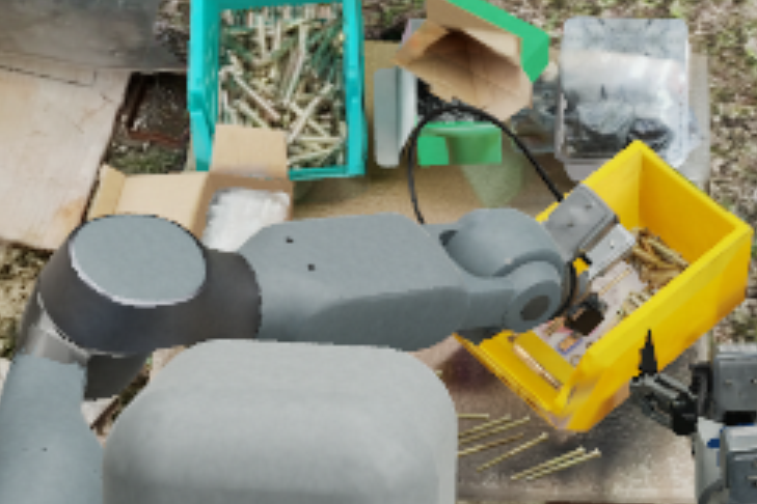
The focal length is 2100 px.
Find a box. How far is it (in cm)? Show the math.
Pixel: (484, 54)
Endpoints: (454, 96), (498, 9)
Span in pixels = √((498 − 454)² + (96 − 9)²) = 97 px
Physical span ≈ 9.4 cm
Depth = focal length × physical span ÷ span in pixels = 2100 × 9.4 ÷ 97 = 203.5 cm
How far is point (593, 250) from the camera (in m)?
1.79
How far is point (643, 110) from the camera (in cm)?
201.9
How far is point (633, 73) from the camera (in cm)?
201.7
